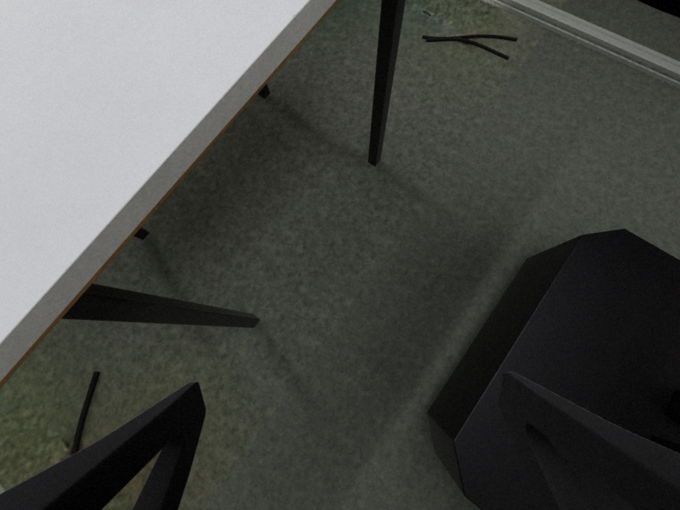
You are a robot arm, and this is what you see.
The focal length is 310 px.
- Which lies at a shorter distance from the camera: the spot at (200, 143) or the spot at (374, 111)?
[A] the spot at (200, 143)
[B] the spot at (374, 111)
- [A]
- How far does the camera sit from the spot at (141, 2)?
[A] 242 millimeters
[B] 479 millimeters
- [A]
- From where this photo was taken, how far away is the spot at (670, 360)?
[A] 591 millimeters
[B] 192 millimeters
[C] 109 millimeters
[D] 337 millimeters
- [A]
- How far does the camera sit from the spot at (261, 86)?
[A] 122 millimeters
[B] 561 millimeters
[C] 261 millimeters
[D] 57 millimeters
- [C]
- For the log: distance between the spot at (670, 360) and the spot at (141, 2)?
[A] 217 millimeters
[B] 105 millimeters
[C] 923 millimeters
[D] 448 millimeters
- [C]
- What depth would a depth sensor at the camera report for the spot at (95, 54)?
[A] 22 millimeters
[B] 231 millimeters
[C] 106 millimeters
[D] 48 millimeters
- [B]
- Camera distance of the spot at (616, 109)?
[A] 236 millimeters
[B] 486 millimeters
[C] 999 millimeters
- [C]
